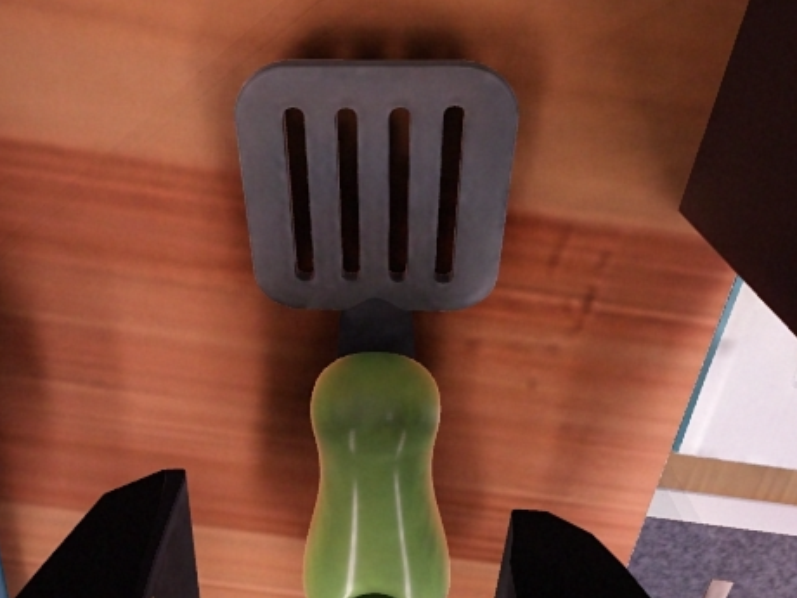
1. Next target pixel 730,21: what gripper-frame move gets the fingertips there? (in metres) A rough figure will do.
0.05 m right / 0.07 m up / 0.02 m forward
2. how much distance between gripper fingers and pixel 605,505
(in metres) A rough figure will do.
0.05 m
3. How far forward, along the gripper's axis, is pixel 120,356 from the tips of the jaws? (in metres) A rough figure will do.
0.02 m
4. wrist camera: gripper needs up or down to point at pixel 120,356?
Up
